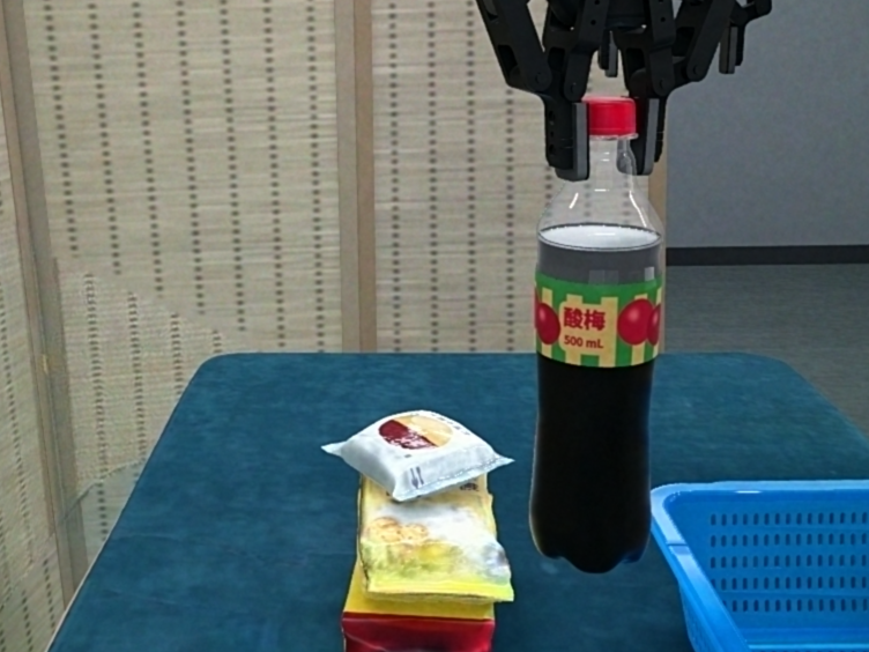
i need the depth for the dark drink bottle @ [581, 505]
approx. 19.8 inches
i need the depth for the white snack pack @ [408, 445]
approx. 26.9 inches
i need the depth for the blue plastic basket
approx. 27.3 inches
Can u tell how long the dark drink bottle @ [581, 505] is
approx. 8.6 inches
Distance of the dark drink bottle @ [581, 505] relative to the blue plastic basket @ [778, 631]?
approx. 11.8 inches
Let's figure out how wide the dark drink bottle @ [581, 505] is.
approx. 2.3 inches
